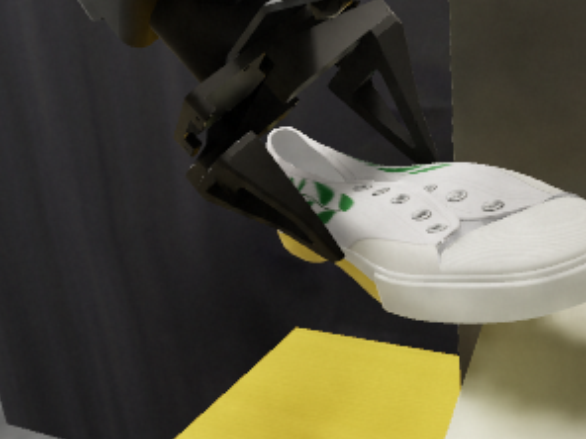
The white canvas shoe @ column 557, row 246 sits 20.7 centimeters from the camera.
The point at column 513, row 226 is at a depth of 22.6 centimeters.
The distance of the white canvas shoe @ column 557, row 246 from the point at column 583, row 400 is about 7.6 centimeters.
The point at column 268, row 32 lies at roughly 27.6 centimeters from the camera.
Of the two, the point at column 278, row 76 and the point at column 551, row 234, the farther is the point at column 278, row 76.
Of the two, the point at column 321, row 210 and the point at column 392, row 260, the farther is the point at column 321, row 210.
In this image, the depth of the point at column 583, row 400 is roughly 23.9 centimeters.
